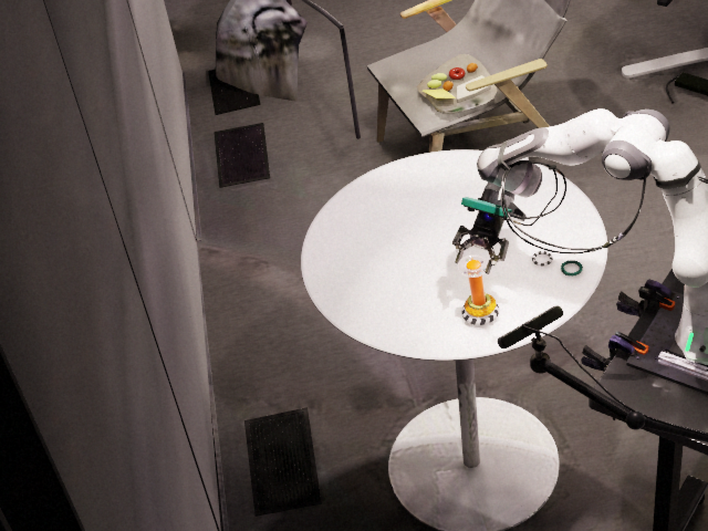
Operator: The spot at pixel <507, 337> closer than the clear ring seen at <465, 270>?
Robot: Yes
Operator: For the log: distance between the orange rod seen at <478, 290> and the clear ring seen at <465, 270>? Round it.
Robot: 0.1 meters
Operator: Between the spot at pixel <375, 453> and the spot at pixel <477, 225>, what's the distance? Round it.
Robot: 1.4 meters
